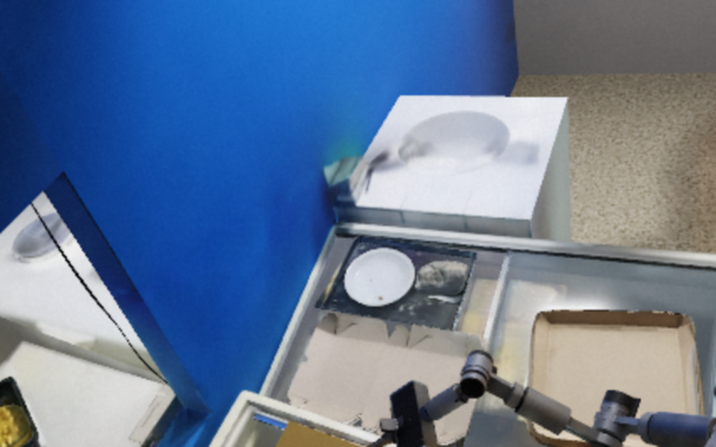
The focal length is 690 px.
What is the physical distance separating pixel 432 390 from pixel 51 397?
1.101 metres

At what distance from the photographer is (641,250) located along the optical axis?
1931mm

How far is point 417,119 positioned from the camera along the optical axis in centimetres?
255.2

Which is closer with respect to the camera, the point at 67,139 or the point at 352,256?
the point at 67,139

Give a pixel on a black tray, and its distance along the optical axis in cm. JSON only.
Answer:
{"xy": [417, 305], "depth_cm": 200.5}

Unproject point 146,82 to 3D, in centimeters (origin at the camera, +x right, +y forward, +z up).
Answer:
(-44.7, 143.4, 29.7)

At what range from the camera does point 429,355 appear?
188.2cm

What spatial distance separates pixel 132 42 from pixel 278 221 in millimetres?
722

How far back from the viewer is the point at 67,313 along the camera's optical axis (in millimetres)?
2209

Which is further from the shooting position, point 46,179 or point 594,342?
point 594,342

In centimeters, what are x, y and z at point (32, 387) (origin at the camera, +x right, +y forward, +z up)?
(-97.7, 198.2, -49.2)

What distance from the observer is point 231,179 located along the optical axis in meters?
1.743

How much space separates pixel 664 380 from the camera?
1673 mm

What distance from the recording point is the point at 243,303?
6.036 ft

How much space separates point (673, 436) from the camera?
1238mm

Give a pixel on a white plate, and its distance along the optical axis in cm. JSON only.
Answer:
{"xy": [378, 280], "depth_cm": 208.9}

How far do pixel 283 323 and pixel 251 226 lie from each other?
360 millimetres

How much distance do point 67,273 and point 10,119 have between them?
1357mm

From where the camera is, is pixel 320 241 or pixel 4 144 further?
pixel 320 241
